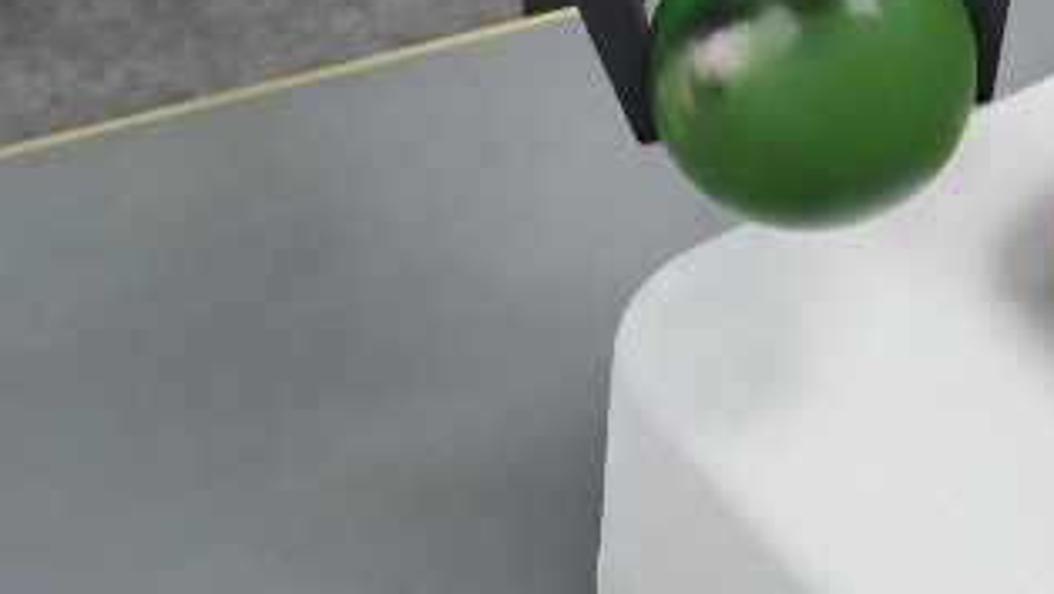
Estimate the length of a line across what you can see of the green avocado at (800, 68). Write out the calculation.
Actual size ≈ 5.7 cm
Endpoints: (647, 68), (975, 68)
Apparent size = 975 − 647 = 328 px
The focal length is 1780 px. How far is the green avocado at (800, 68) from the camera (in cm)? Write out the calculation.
Distance from the camera = focal length × actual size / apparent size = 1780 × 5.7 / 328 = 30.9 cm
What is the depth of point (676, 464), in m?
0.359
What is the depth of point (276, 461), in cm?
46.9
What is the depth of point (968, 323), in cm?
37.5
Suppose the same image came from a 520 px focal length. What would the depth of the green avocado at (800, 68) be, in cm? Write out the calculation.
Distance from the camera = focal length × actual size / apparent size = 520 × 5.7 / 328 = 9.0 cm
